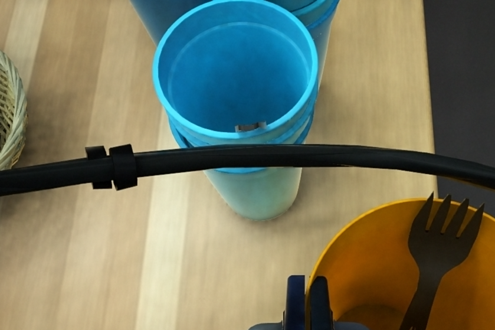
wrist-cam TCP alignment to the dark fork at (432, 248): 5.2 cm right, then 0.8 cm up
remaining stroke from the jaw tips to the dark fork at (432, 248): 2.8 cm
